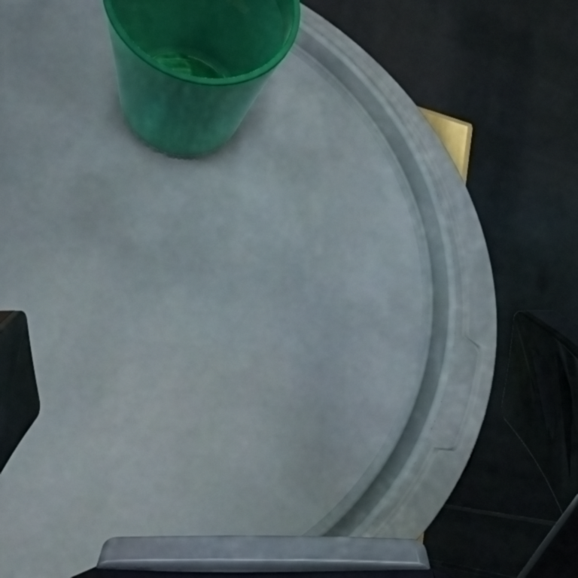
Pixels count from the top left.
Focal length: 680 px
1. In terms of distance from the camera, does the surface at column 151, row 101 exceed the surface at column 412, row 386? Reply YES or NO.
NO
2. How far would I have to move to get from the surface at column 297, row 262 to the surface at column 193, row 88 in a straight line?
approx. 106 mm
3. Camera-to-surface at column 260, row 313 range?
approx. 316 mm
